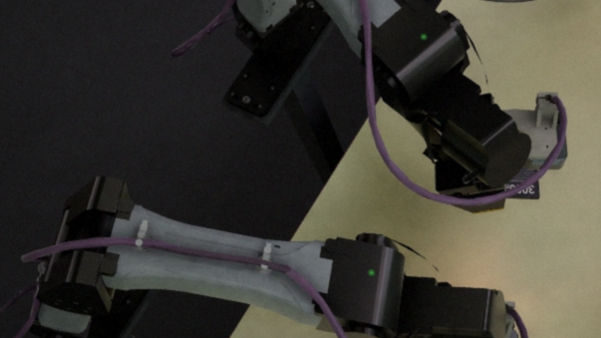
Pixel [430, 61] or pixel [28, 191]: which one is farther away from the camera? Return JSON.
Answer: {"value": "pixel [28, 191]"}
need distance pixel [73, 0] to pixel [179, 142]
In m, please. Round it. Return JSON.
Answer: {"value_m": 0.6}
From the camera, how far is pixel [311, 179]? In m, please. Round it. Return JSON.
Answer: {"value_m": 2.0}
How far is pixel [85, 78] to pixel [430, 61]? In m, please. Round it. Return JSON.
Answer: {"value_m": 1.7}
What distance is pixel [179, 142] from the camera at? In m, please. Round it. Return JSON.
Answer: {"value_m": 2.1}
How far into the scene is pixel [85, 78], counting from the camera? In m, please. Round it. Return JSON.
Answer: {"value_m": 2.3}
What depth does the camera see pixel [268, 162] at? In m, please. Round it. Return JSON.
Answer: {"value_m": 2.0}
